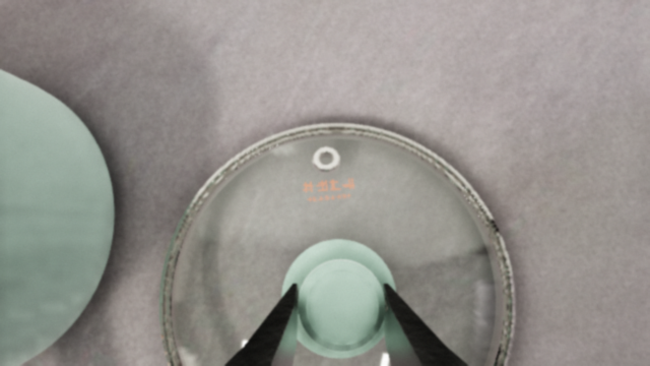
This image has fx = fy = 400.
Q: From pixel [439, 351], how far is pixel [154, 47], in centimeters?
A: Straight line: 20.5 cm.
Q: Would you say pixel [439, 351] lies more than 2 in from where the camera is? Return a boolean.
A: True
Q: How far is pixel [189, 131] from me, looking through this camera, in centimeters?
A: Its depth is about 21.2 cm.
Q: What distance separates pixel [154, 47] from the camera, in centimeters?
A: 21.8 cm.
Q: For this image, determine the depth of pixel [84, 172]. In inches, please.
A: 7.1 in, roughly.
